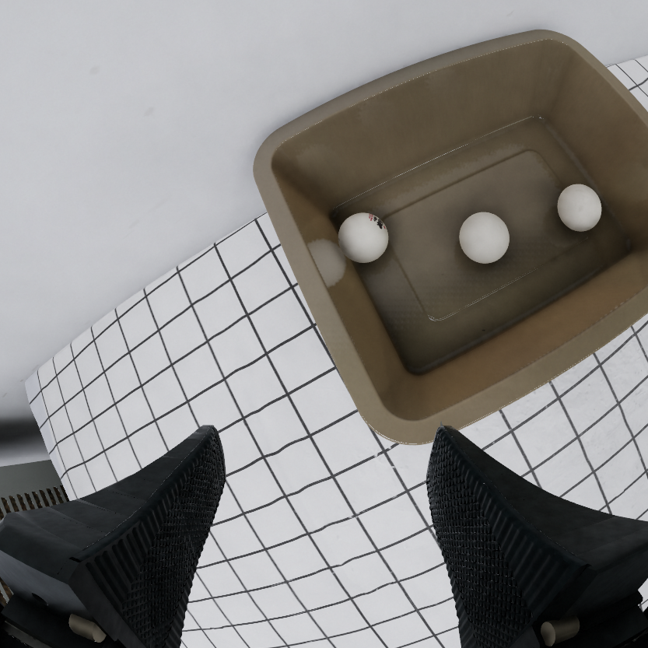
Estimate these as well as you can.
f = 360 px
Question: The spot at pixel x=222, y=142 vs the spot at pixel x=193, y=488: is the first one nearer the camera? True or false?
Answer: False.

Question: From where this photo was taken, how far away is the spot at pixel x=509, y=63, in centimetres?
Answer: 20.8 cm.

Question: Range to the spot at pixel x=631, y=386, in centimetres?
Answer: 22.3 cm.

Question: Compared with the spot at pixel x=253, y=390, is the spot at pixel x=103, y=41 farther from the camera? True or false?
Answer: False.

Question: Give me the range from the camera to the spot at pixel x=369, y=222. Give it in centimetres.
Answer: 25.4 cm.

